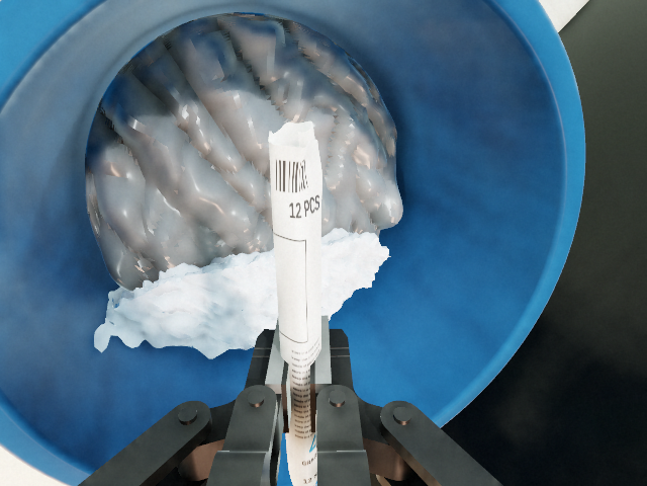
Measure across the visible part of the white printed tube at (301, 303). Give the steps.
Actual size ≈ 1.4 cm
Edges: (278, 305), (321, 303)
Size in the image = √((321 − 278)² + (305 − 303)²) = 43 px
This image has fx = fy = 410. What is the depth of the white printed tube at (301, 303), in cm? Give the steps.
Distance = focal length × actual size ÷ size in the image = 410 × 1.4 ÷ 43 = 13.3 cm
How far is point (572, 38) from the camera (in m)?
0.49
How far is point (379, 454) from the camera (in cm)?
11.5
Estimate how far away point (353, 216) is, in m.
0.34
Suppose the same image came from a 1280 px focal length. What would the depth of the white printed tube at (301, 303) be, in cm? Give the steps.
Distance = focal length × actual size ÷ size in the image = 1280 × 1.4 ÷ 43 = 41.7 cm
